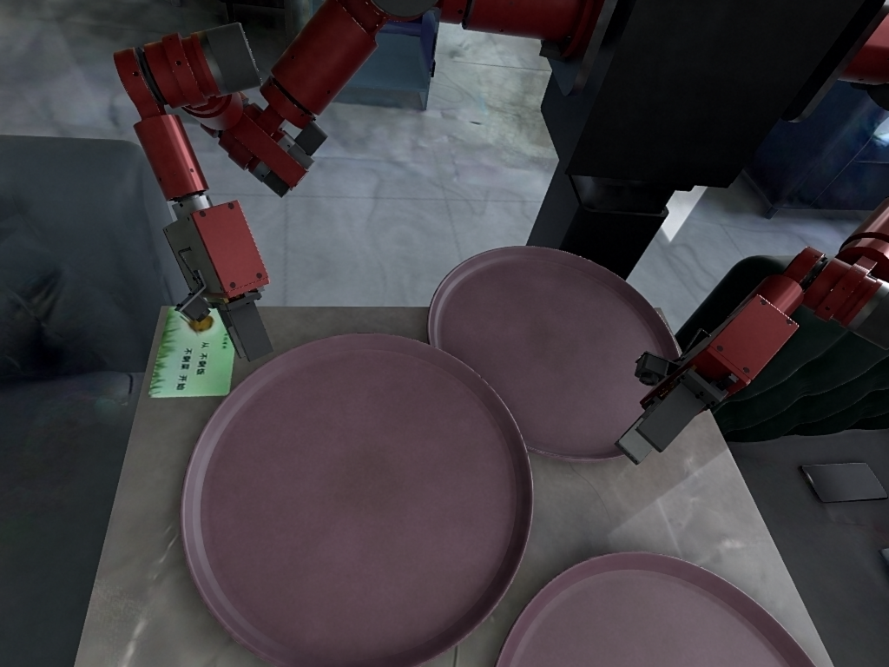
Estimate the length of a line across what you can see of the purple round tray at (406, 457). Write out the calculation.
Actual span ≈ 35.3 cm
Edge pixels: (179, 499), (533, 499)
Apparent span = 533 - 179 = 354 px
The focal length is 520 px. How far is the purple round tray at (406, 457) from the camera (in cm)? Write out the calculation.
Depth = focal length × actual span / apparent span = 520 × 35.3 / 354 = 51.9 cm
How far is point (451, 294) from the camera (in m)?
0.737
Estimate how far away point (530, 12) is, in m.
0.632
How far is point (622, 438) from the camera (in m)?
0.507
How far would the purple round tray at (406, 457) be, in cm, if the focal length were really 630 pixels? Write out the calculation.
Depth = focal length × actual span / apparent span = 630 × 35.3 / 354 = 62.8 cm
